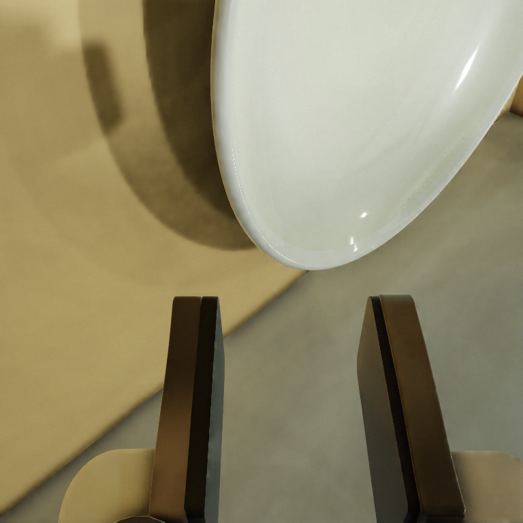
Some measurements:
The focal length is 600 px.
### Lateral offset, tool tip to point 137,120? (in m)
Around 0.038 m left.

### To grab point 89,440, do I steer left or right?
Left, I think.

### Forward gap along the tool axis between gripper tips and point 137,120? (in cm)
About 6.9 cm.

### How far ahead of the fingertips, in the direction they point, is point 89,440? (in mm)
39 mm.

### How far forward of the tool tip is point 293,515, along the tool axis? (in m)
0.013 m from the fingertips.

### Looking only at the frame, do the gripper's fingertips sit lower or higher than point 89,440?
In the frame, the gripper's fingertips appear higher than point 89,440.

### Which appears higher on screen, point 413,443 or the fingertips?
In the picture, the fingertips appear higher than point 413,443.

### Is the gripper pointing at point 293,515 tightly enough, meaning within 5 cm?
no

